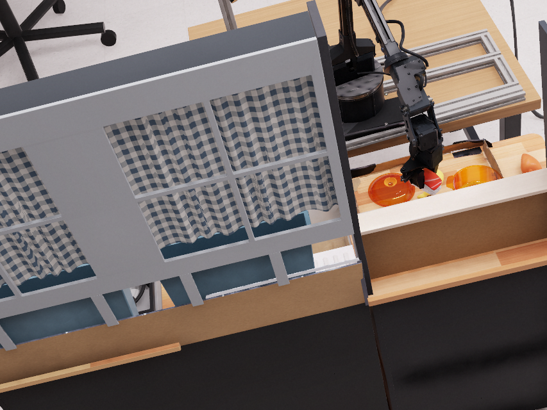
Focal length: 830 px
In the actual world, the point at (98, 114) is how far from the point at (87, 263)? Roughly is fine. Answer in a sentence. The distance from the point at (98, 114) to the point at (87, 263) is 30 cm.
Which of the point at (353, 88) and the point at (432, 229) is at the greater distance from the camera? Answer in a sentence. Of the point at (353, 88) and the point at (432, 229), the one sitting further away is the point at (353, 88).
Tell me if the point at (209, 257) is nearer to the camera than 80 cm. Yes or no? no
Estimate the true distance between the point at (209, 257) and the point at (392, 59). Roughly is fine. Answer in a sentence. The distance from the point at (209, 257) to the point at (392, 59) is 42 cm.
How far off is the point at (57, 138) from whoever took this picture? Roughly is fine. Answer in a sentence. Measured from the camera, the point at (57, 138) is 104 cm away.
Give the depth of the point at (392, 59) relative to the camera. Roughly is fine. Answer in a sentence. From the lens, the point at (392, 59) is about 129 cm away.
